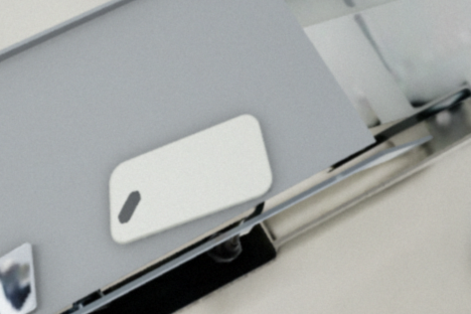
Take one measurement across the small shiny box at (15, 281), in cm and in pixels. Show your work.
Actual size ≈ 4.8 cm
Opposite edges: (4, 255), (29, 311)
Size in pixels = √((29 − 4)² + (311 − 255)²) = 61 px
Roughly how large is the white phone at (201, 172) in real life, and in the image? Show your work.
Actual size ≈ 13.8 cm
Opposite edges: (110, 205), (266, 150)
Size in pixels = √((266 − 110)² + (205 − 150)²) = 165 px
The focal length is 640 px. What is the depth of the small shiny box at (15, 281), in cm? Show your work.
Depth = focal length × actual size ÷ size in pixels = 640 × 4.8 ÷ 61 = 50.4 cm
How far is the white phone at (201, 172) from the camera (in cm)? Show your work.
Depth = focal length × actual size ÷ size in pixels = 640 × 13.8 ÷ 165 = 53.5 cm
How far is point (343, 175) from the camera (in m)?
0.538
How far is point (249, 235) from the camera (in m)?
0.668
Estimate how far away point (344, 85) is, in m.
0.736
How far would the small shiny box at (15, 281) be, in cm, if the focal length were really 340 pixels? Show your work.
Depth = focal length × actual size ÷ size in pixels = 340 × 4.8 ÷ 61 = 26.8 cm
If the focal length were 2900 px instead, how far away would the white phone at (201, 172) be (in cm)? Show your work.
Depth = focal length × actual size ÷ size in pixels = 2900 × 13.8 ÷ 165 = 242.5 cm
